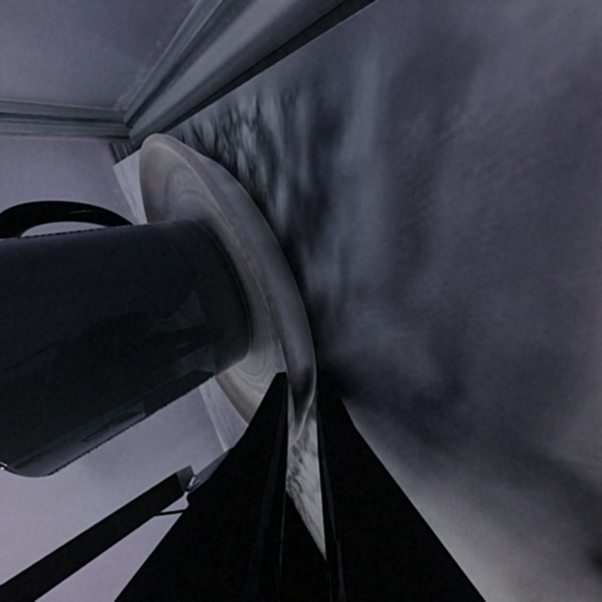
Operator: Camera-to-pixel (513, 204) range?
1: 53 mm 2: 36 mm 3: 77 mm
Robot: 2
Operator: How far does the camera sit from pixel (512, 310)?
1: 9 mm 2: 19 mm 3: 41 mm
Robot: 3
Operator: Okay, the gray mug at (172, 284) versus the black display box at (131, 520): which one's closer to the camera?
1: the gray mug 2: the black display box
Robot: 1
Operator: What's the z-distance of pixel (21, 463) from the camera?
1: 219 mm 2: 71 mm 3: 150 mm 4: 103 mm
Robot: 2
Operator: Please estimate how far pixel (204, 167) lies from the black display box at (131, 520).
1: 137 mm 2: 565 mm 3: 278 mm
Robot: 3
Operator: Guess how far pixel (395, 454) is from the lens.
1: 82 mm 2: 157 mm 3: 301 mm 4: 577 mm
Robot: 1
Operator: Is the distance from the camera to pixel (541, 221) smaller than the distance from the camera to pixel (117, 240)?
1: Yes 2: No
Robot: 1
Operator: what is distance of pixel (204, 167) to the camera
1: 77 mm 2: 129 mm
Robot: 1
